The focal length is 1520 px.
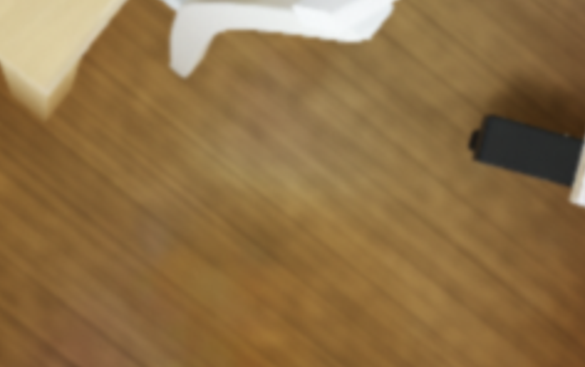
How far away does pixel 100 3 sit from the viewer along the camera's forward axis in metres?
1.194

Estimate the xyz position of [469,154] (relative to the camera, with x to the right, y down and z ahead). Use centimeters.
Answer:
(23.0, -3.7, 200.5)

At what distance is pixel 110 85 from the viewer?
1.930 m

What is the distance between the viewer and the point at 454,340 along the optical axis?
2002 millimetres

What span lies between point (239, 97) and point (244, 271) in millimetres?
223

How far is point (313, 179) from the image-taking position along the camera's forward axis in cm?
197.2

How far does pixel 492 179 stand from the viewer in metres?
2.010

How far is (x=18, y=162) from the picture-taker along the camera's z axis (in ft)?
6.268

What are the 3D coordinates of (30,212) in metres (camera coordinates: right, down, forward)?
(-0.331, 0.036, 1.913)

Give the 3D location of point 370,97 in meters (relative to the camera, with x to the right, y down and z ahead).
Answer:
(0.101, -0.111, 1.984)

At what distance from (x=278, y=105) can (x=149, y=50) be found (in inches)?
7.10

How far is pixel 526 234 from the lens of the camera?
201.7 cm

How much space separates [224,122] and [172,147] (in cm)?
7.4

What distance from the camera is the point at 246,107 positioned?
1.958 metres

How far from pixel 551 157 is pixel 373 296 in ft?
0.948

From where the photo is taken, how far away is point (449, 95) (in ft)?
6.566
